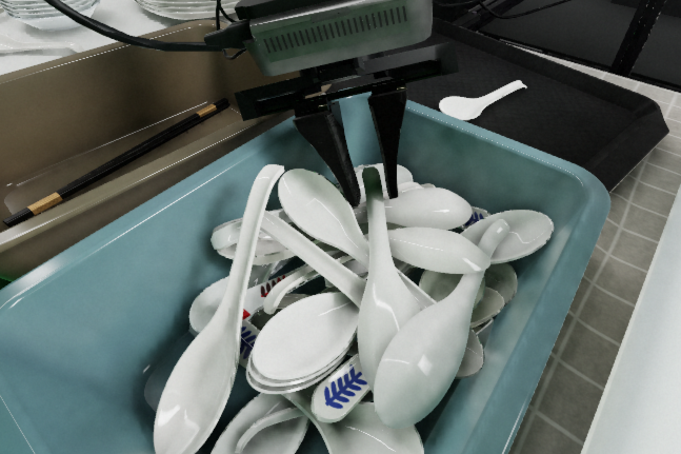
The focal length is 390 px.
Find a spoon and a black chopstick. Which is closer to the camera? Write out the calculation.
Spoon: at (404, 391), depth ~ 18.1 cm
Black chopstick: at (33, 210), depth ~ 33.5 cm
Depths: 18.1 < 33.5
Answer: spoon
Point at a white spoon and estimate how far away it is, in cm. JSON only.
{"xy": [386, 304], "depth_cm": 21.1}
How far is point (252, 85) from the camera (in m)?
0.432
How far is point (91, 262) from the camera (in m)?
0.206
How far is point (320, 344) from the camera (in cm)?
21.9
